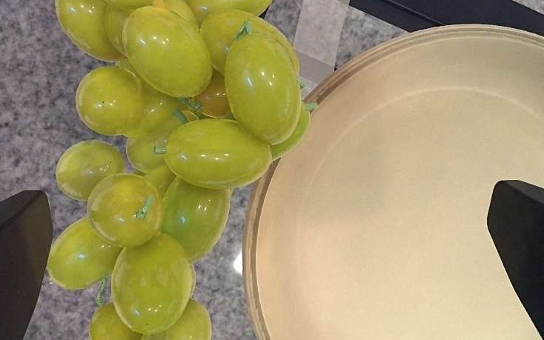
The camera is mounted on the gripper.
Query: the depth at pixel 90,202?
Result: about 149 mm
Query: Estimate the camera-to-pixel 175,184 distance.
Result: about 170 mm
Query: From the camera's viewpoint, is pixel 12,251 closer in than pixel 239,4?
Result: yes
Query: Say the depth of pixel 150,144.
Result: about 178 mm
